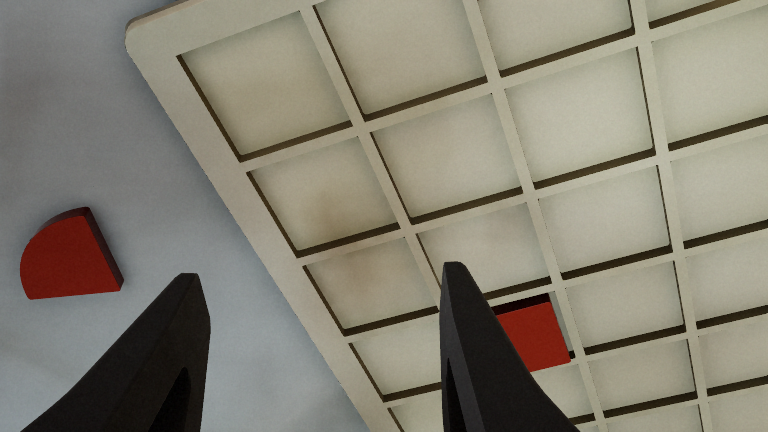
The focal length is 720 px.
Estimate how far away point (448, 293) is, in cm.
10.6
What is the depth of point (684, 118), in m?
0.15
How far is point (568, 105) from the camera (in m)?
0.15
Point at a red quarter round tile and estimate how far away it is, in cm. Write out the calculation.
Location: (68, 242)
Edges: (22, 256), (108, 248)
Size in pixels = √((108 - 22)² + (256 - 248)²) = 86 px
Physical size ≈ 2.1 cm
Distance = focal length × physical size / size in pixels = 720 × 2.1 / 86 = 17.6 cm
